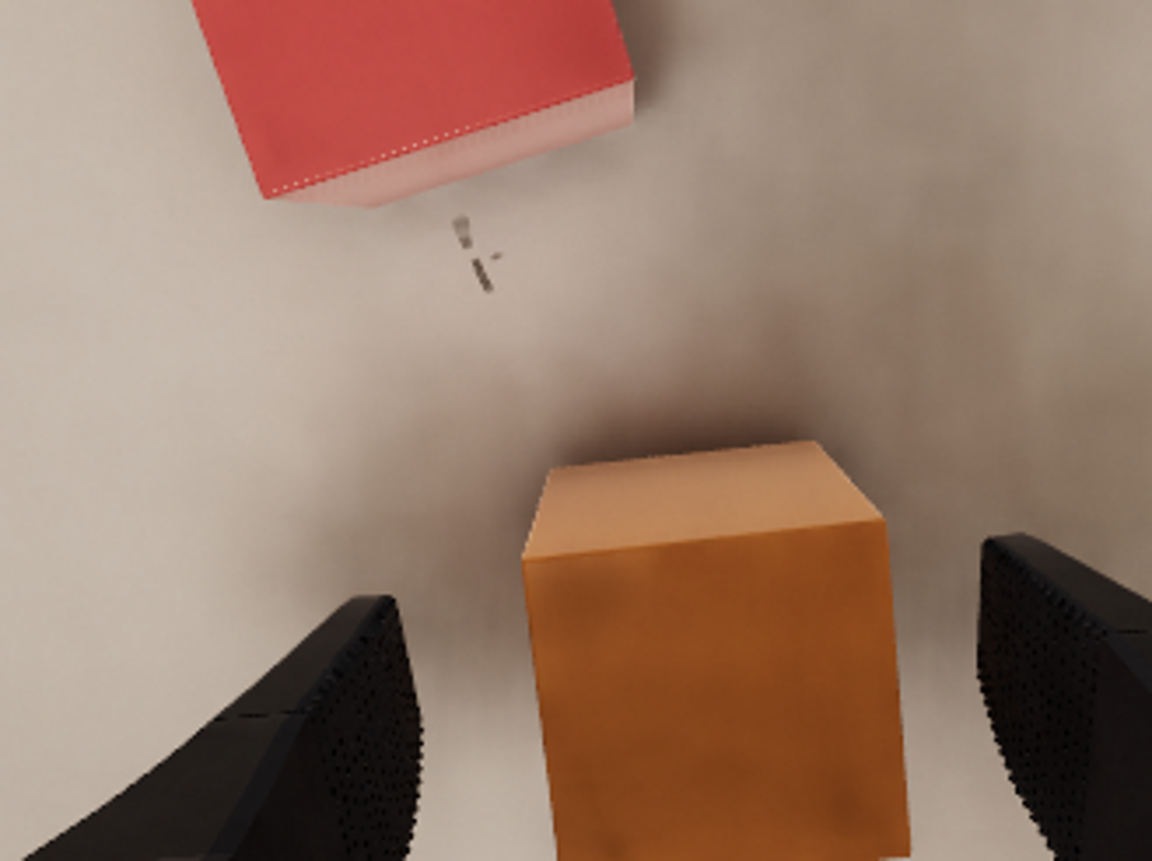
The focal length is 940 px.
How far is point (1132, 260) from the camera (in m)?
0.138
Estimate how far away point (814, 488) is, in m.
0.115
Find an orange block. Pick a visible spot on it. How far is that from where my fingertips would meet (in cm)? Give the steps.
Where the fingertips would meet: pixel (694, 616), depth ≈ 12.1 cm
Orange block: pixel (663, 666), depth ≈ 10.3 cm
Ahead = object depth - fingertip depth = 10.3 - 12.1 = -1.8 cm
Right of the fingertips ≈ -0.4 cm
Down from the fingertips ≈ 0.1 cm
Total distance = √(ahead² + right² + down²) = √((-1.8)² + (-0.4)² + 0.1²) = 1.8 cm
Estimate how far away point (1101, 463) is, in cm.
14.2
